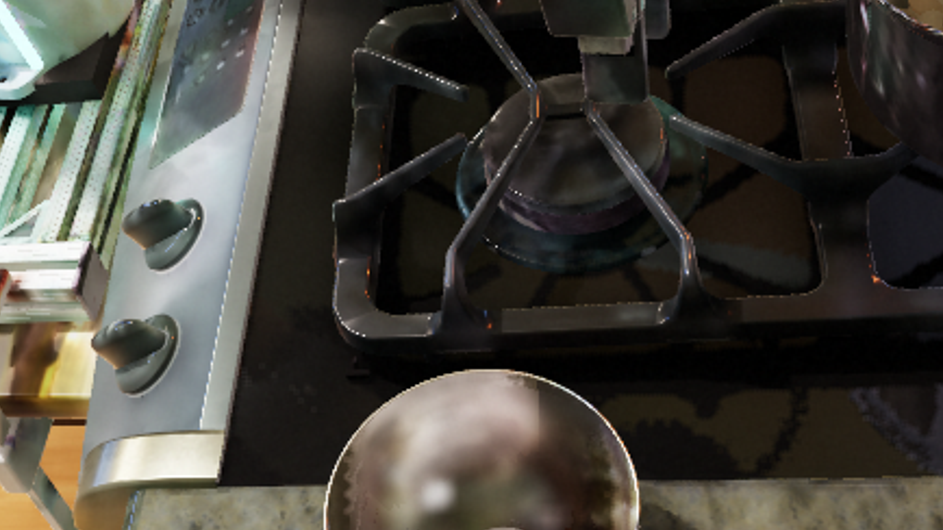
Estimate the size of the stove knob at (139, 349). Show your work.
True size ≈ 4.1 cm
Edge pixels: (115, 366), (180, 323)
Size in the image = √((180 − 115)² + (366 − 323)²) = 78 px
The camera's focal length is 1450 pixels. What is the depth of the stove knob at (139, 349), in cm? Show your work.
Distance = focal length × true size ÷ size in the image = 1450 × 4.1 ÷ 78 = 76.2 cm
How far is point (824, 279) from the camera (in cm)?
61.9
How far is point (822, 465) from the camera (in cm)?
58.8
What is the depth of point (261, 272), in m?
0.742
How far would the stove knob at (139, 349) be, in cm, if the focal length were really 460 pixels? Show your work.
Distance = focal length × true size ÷ size in the image = 460 × 4.1 ÷ 78 = 24.2 cm
